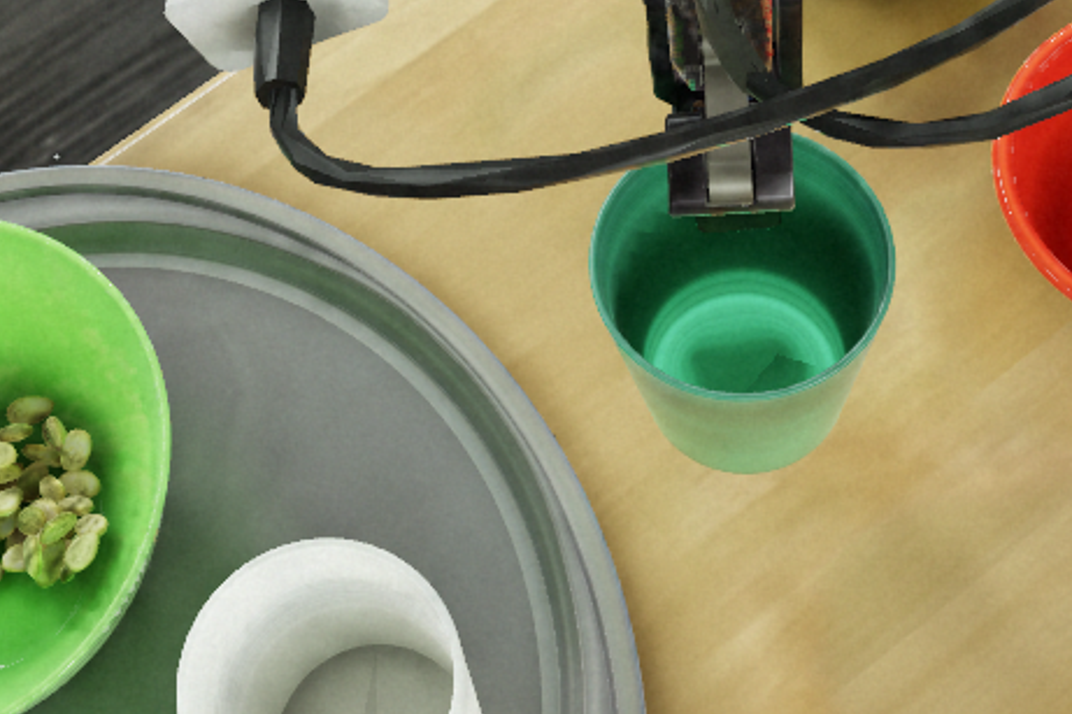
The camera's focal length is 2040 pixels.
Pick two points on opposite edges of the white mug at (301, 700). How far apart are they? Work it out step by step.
True span ~ 7.5 cm
Opposite edges: (176, 700), (476, 700)
Span in the image = 476 - 176 = 300 px
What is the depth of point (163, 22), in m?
1.63
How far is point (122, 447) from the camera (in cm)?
61.8
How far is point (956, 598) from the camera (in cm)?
58.0
